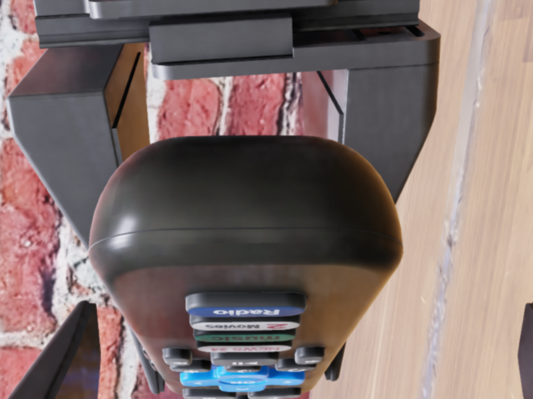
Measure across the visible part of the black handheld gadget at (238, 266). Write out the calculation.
Physical size ≈ 3.9 cm
Endpoints: (92, 266), (397, 266)
Size in the image = 397 − 92 = 305 px
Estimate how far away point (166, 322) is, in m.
0.123
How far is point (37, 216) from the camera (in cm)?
73.6
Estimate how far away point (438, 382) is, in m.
0.508
